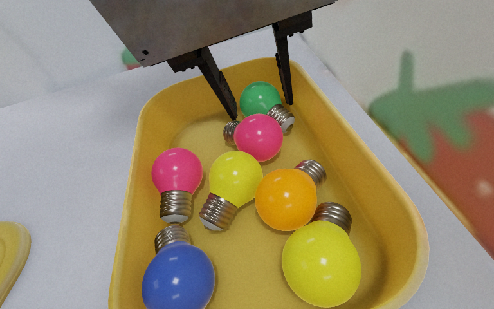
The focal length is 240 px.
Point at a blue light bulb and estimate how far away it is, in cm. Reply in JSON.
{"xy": [182, 284], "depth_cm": 12.8}
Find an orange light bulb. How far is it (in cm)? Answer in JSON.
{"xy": [281, 190], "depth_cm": 15.0}
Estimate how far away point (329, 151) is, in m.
0.208
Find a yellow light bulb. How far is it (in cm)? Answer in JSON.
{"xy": [328, 250], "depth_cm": 12.1}
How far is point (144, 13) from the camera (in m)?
0.150
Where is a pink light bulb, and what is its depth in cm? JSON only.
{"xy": [183, 178], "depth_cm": 18.9}
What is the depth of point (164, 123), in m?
0.263
